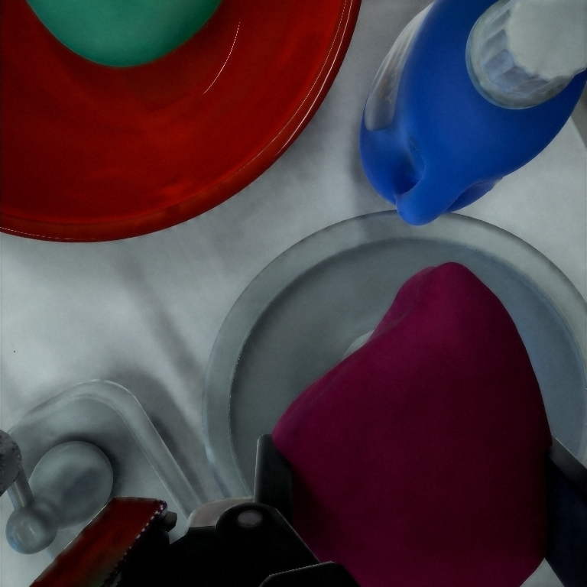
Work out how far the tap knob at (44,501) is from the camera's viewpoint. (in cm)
22.3 cm
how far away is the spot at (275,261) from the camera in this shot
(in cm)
26.8 cm
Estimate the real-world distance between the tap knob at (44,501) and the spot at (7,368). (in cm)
7.4 cm
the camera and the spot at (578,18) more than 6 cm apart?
yep
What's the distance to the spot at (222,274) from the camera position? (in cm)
27.1 cm
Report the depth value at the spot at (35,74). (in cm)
23.3 cm
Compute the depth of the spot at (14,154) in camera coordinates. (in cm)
21.8 cm
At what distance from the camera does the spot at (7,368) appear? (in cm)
27.7 cm
